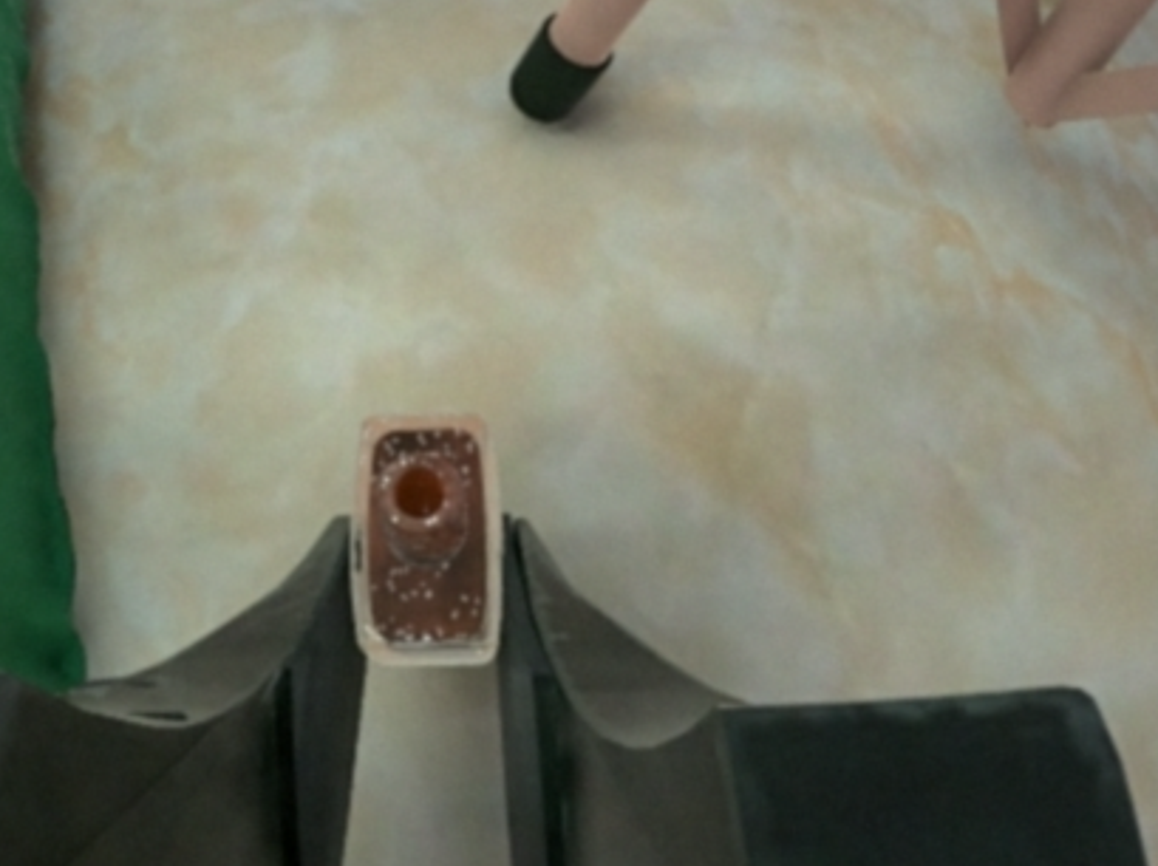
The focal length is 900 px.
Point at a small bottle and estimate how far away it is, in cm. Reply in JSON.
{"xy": [417, 474], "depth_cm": 11.5}
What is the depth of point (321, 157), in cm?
22.4
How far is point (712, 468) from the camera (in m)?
0.190
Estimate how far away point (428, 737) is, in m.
0.171
